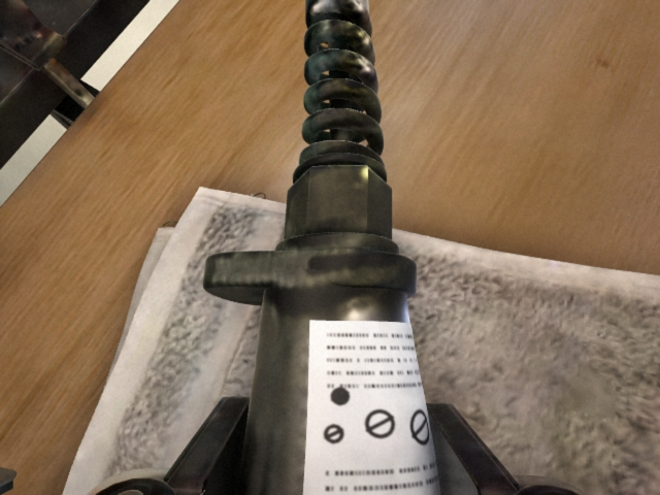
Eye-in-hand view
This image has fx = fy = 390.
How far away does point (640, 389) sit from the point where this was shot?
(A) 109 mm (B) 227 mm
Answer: (A)
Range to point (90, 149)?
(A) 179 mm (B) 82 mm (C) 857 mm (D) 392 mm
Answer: (A)
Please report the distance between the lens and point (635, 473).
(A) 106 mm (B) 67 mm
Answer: (A)
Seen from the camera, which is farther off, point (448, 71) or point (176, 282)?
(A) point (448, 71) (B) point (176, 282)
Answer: (A)
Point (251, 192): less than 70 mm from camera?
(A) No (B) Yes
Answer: (A)
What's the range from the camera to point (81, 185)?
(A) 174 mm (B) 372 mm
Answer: (A)
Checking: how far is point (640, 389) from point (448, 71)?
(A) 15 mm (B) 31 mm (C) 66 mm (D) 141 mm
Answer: (D)
